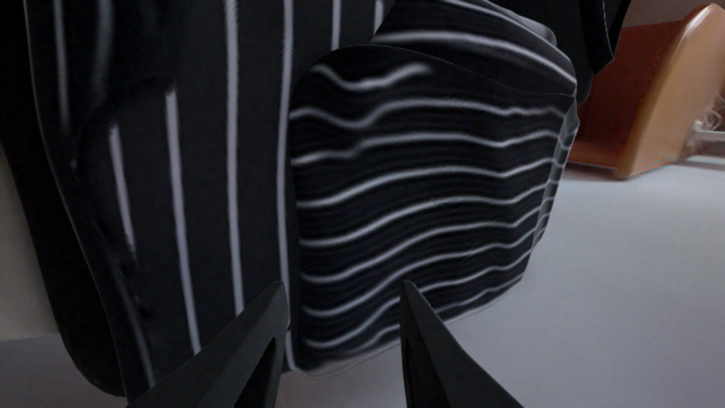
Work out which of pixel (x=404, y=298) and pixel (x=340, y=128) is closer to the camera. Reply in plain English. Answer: Checking pixel (x=404, y=298) against pixel (x=340, y=128), the one with less depth is pixel (x=404, y=298).
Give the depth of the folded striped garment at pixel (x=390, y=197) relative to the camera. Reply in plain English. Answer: The distance between the camera and the folded striped garment at pixel (x=390, y=197) comes out to 14 cm.
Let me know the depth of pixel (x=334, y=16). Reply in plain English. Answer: In this image, the depth of pixel (x=334, y=16) is roughly 11 cm.
